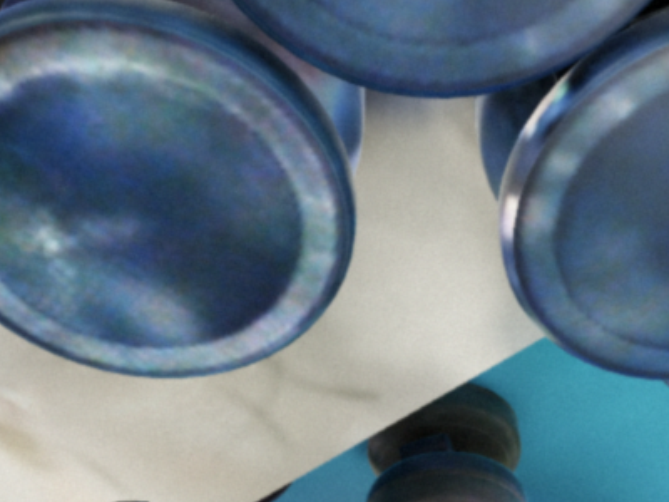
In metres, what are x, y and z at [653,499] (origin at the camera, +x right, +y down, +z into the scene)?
(0.142, 0.111, 0.357)

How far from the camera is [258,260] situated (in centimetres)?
12.0

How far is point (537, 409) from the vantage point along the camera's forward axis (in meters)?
0.327

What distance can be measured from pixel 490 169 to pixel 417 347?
5.8cm

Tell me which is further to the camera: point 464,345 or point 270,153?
point 464,345

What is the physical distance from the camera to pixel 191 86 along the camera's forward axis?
10.5cm

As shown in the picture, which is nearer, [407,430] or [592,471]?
[407,430]

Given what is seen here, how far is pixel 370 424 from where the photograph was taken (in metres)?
0.201

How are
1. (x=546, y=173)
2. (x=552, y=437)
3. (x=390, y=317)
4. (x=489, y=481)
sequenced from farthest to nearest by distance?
(x=552, y=437), (x=489, y=481), (x=390, y=317), (x=546, y=173)

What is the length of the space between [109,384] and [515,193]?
12.3 centimetres

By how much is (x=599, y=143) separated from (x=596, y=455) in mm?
269

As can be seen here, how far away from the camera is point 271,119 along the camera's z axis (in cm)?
10.7

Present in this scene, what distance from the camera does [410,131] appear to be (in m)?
0.153

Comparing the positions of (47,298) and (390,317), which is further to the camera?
(390,317)

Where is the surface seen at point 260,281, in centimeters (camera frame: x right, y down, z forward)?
(-1.1, 0.5, 12.2)

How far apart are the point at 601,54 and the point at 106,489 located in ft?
0.574

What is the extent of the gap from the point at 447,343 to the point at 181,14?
0.105 m

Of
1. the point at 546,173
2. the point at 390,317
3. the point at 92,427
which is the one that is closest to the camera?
the point at 546,173

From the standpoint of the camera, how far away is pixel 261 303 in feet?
0.410

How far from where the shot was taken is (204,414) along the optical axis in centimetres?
20.2

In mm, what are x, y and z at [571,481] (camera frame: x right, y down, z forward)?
(104, 101, 352)

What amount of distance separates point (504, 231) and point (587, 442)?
0.825ft

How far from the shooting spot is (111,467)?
216mm
